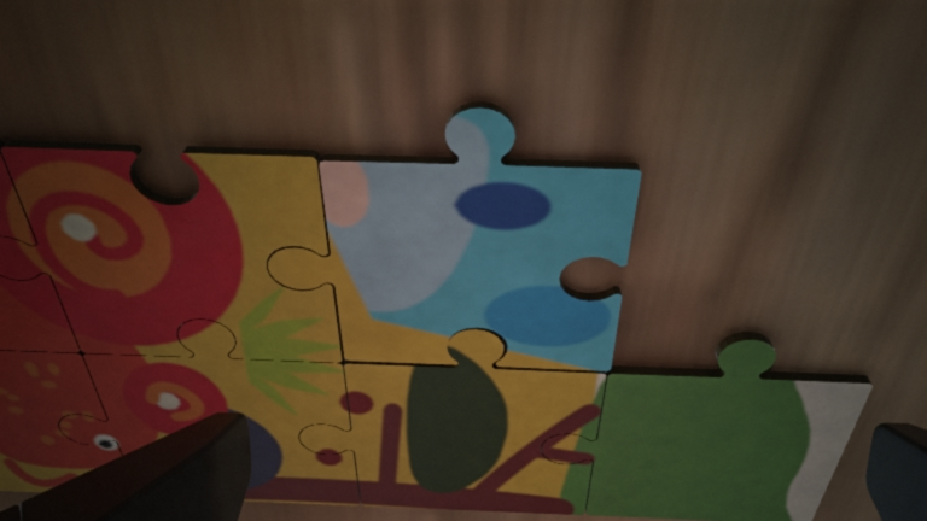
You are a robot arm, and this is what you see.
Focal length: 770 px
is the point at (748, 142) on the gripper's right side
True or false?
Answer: True
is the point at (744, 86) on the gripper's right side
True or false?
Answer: True
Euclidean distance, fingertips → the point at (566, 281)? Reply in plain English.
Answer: Measured at the fingertips, my distance to the point at (566, 281) is 5.3 cm.
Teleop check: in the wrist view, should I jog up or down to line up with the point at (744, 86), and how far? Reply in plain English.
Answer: The up/down move of the end effector in its own frame that lines it up with the point at (744, 86) is 4.9 cm up.
